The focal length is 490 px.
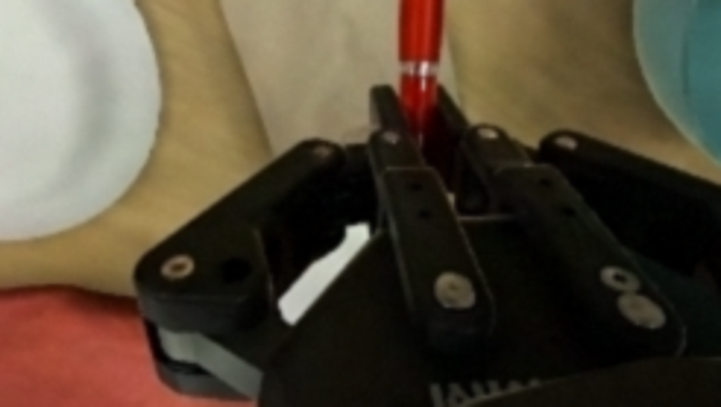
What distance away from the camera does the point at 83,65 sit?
0.203m

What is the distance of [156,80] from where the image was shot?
219mm

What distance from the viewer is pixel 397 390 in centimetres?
7.0

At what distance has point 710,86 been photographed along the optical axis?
0.824ft

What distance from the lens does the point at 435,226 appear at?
89 millimetres

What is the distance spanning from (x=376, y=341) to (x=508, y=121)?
0.209m

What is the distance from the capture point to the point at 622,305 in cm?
7.6

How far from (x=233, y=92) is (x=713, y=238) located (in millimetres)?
194

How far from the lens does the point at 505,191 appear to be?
0.103 metres

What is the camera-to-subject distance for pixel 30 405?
0.286 metres

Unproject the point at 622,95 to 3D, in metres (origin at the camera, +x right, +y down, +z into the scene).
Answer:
(0.135, -0.060, 0.260)

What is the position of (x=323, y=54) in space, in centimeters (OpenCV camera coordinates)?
(-1.9, -7.2, 22.1)

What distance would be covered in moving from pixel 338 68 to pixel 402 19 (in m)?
0.092
